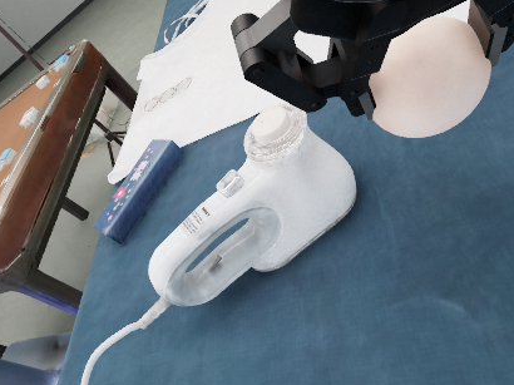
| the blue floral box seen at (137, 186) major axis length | 15.8 cm |
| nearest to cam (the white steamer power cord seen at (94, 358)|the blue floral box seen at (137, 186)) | the white steamer power cord |
